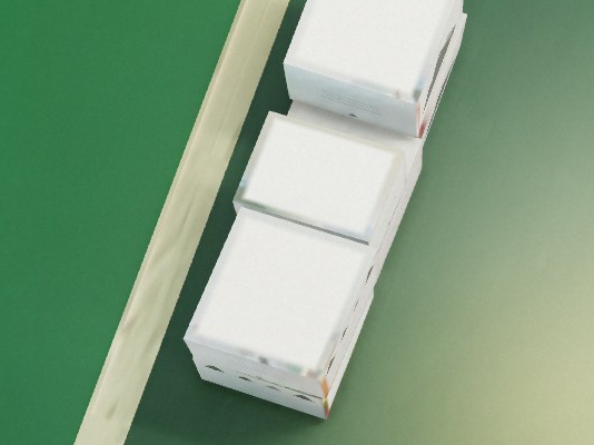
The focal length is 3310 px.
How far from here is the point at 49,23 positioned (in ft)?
8.155

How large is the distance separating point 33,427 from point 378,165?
1.213 ft

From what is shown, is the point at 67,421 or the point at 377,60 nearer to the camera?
the point at 377,60

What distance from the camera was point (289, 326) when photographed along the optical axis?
2.212 meters

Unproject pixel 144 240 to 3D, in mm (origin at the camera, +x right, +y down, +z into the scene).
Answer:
(-113, 14, 2451)

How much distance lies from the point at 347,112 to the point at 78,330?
0.270 meters

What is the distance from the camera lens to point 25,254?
2.451 meters

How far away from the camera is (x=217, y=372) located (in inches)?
92.81

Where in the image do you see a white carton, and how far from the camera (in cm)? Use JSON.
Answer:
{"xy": [259, 318], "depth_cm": 221.3}

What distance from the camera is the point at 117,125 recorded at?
246.9 cm

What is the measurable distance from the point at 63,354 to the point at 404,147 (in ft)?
0.992

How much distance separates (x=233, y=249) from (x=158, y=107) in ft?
0.907

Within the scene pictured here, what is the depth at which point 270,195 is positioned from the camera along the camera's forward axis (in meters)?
2.230

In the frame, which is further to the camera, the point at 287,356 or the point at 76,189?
the point at 76,189

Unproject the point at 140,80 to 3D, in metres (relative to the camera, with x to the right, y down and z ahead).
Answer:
(-0.117, -0.106, 2.475)

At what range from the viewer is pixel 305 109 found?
2354mm

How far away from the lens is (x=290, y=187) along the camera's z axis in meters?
2.229
